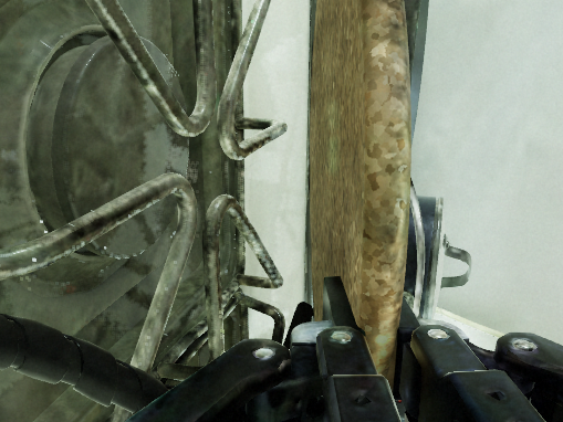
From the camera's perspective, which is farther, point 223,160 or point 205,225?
point 223,160

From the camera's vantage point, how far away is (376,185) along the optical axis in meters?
0.12

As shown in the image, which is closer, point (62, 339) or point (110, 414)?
point (62, 339)

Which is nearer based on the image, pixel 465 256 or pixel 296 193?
pixel 296 193

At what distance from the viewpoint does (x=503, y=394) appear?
0.09 meters

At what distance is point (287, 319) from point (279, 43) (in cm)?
24.2

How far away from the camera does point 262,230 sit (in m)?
0.39

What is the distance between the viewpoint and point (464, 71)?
73.1 centimetres

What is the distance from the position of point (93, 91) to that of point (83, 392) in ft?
0.37

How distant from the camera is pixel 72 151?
0.601ft

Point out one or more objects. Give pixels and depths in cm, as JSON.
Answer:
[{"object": "round brown cork mat", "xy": [352, 25], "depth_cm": 13.9}, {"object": "stove grate", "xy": [231, 109], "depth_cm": 22.2}]

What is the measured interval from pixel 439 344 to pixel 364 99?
0.06m

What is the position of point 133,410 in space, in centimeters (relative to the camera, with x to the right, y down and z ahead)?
(-3.4, 4.6, 12.2)

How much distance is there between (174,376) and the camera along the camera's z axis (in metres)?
0.25

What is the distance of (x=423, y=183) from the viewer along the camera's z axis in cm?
79.7

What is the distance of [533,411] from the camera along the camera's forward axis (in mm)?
89

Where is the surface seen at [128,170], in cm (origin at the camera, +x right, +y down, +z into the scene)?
(-6.1, -1.6, 21.4)

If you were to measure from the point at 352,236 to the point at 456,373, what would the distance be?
49 mm
